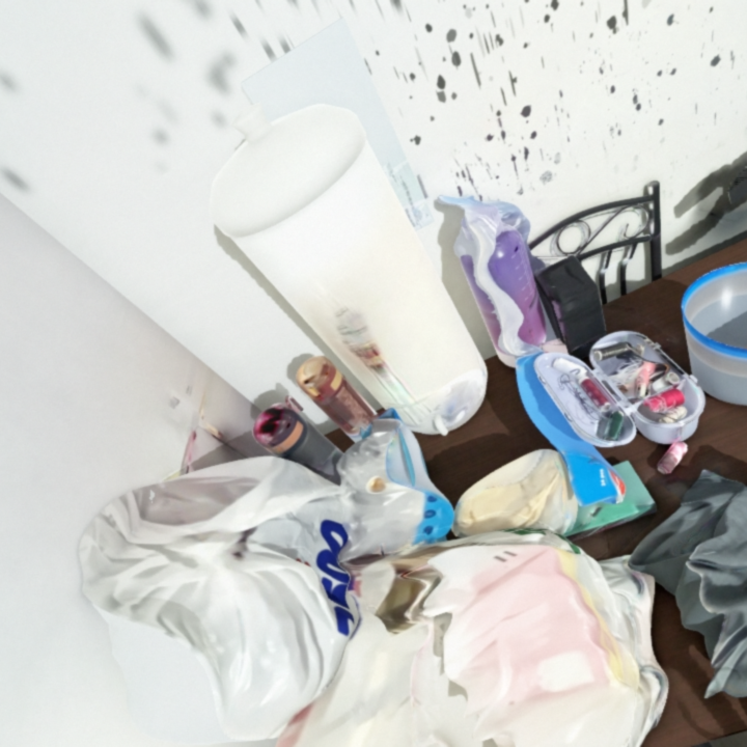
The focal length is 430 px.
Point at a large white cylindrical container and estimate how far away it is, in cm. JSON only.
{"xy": [350, 257], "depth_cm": 53.4}
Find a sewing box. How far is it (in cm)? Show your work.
Location: (591, 430)
Edge pixels: (561, 412), (687, 374)
Apparent span = √((687 − 561)² + (412 − 374)²) = 132 px
Real span ≈ 19.8 cm
Distance = focal length × real span ÷ apparent span = 430 × 19.8 ÷ 132 = 64.5 cm
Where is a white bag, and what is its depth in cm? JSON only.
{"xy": [177, 610], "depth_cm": 45.1}
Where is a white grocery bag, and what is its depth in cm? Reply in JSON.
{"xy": [550, 657], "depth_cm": 43.9}
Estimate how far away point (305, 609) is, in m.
0.464
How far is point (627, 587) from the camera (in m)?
0.535
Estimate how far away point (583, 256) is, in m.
0.832
